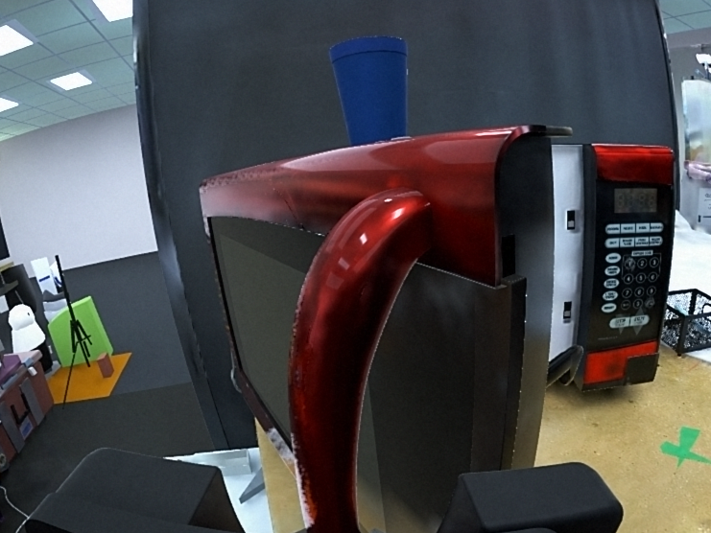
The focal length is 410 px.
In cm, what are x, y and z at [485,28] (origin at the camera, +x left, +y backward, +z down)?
(-34.3, -91.1, -63.6)

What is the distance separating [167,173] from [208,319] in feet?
1.102

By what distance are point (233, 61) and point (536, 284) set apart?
34.12 inches

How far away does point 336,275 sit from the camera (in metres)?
0.087

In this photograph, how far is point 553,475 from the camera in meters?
0.042

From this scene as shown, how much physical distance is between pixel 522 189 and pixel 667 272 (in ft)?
1.254

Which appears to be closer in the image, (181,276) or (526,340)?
(526,340)

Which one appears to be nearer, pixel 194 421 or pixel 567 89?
pixel 567 89

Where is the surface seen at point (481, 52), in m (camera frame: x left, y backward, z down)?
(-0.325, -0.922, -0.561)

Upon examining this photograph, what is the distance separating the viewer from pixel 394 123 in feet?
1.301

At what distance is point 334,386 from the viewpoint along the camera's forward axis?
89 millimetres

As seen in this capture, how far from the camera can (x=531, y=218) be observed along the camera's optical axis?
89 millimetres

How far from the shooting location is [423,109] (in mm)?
912

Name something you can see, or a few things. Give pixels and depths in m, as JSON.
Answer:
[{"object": "blue plastic cup", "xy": [382, 82], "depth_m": 0.378}]

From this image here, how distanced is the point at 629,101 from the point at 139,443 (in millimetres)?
2357

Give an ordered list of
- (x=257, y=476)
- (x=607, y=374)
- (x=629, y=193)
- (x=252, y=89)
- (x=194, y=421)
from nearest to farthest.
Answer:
1. (x=629, y=193)
2. (x=607, y=374)
3. (x=257, y=476)
4. (x=252, y=89)
5. (x=194, y=421)

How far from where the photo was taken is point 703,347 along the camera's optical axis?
1.427ft

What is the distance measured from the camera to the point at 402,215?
0.089m
